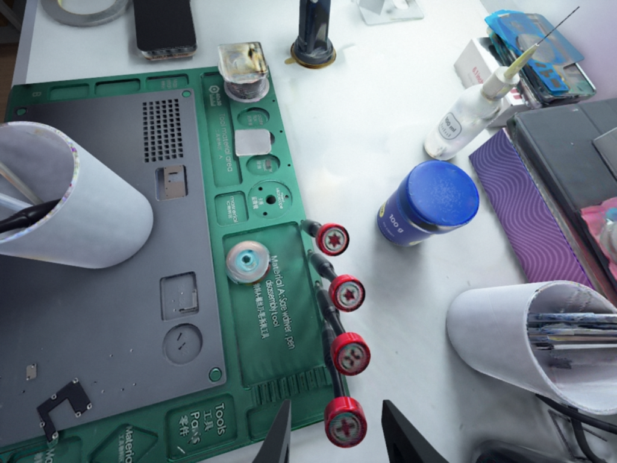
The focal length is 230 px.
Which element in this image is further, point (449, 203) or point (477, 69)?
point (477, 69)

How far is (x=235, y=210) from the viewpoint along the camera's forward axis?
9.37 inches

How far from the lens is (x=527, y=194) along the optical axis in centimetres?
24.4

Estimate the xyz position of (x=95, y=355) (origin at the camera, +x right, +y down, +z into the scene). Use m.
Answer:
(-0.172, 0.100, 0.185)

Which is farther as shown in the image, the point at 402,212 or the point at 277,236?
the point at 277,236

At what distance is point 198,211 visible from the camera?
8.98 inches

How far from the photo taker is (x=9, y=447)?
0.546 ft

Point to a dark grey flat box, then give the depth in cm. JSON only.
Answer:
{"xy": [563, 173], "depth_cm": 22.6}

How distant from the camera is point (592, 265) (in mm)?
208

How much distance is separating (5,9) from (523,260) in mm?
2034

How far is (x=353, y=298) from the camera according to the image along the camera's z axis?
0.396 ft

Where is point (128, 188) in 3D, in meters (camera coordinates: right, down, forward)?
(-0.151, -0.036, 0.192)

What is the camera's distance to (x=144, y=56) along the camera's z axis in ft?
1.012

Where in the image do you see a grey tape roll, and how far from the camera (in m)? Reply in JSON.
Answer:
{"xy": [55, 9], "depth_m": 0.321}

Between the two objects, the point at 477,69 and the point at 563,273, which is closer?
the point at 563,273

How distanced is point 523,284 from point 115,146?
0.408 metres

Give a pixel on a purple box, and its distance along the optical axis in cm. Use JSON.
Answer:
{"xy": [513, 196], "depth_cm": 25.8}

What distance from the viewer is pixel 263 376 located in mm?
196

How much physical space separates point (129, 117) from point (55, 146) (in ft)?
0.360

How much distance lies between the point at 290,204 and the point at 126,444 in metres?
0.236
